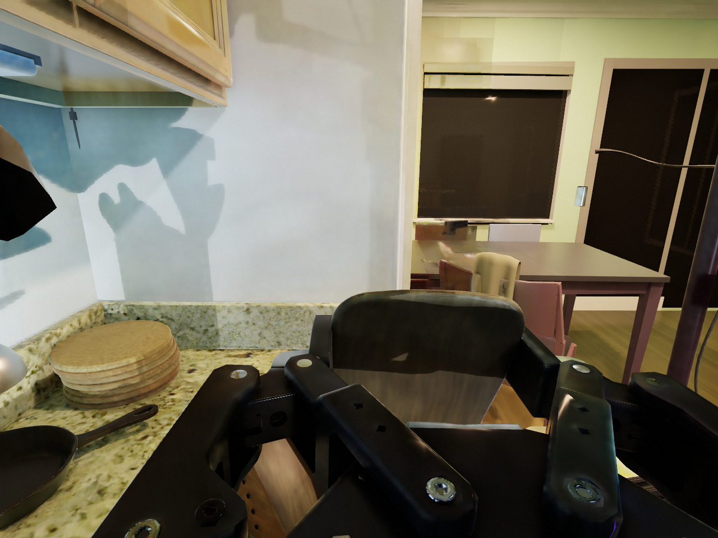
Prompt: How far does the round mat at (x=112, y=338) sit from the surface at (x=705, y=505)?
Response: 777 mm

Prompt: am i right that the round mat at (x=112, y=338) is further from camera than the black skillet at (x=31, y=474)
Response: Yes

Prompt: depth of the surface at (x=705, y=505)
Response: 93 mm or so.

Prompt: What's the camera's distance to the surface at (x=572, y=402)?
Response: Estimated at 93 mm.

Prompt: Depth check: is the surface at (x=153, y=346) in front of the surface at (x=287, y=217) from the camera's point of view?
Response: Yes

Prompt: Let me know the depth of the surface at (x=300, y=202).
Response: The camera is 729 mm from the surface at (x=300, y=202).

Prompt: between the surface at (x=634, y=409) and the surface at (x=351, y=477) which is further from camera
Response: the surface at (x=634, y=409)

